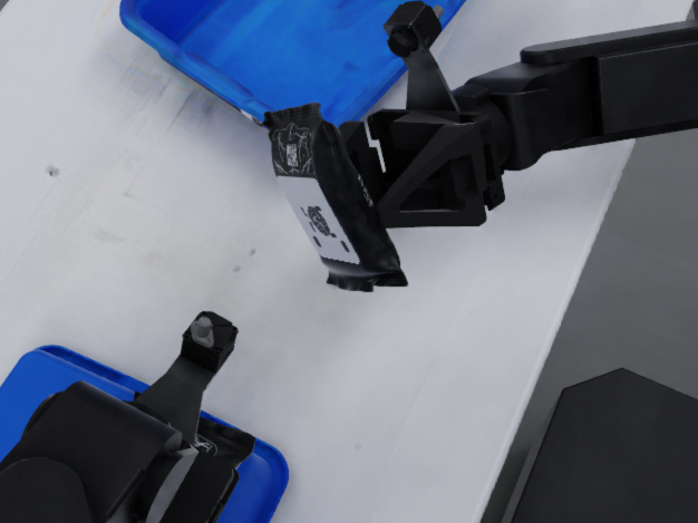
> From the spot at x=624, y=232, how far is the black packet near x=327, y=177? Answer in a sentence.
As the crow flies, the spot at x=624, y=232 to the black packet near x=327, y=177 is 124.6 cm.
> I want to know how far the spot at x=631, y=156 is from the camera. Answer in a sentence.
The range from the camera to the spot at x=631, y=156 is 183.7 cm.
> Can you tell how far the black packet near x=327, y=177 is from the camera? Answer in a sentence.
The picture puts the black packet near x=327, y=177 at a depth of 62.1 cm.
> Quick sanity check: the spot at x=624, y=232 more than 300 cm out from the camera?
no
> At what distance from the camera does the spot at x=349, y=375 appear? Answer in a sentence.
The camera is separated from the spot at x=349, y=375 by 85.7 cm.
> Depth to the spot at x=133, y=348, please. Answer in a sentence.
The z-distance from the camera to the spot at x=133, y=348 is 86.4 cm.
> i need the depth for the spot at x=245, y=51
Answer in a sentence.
Along the camera's viewing axis, the spot at x=245, y=51 is 99.2 cm out.
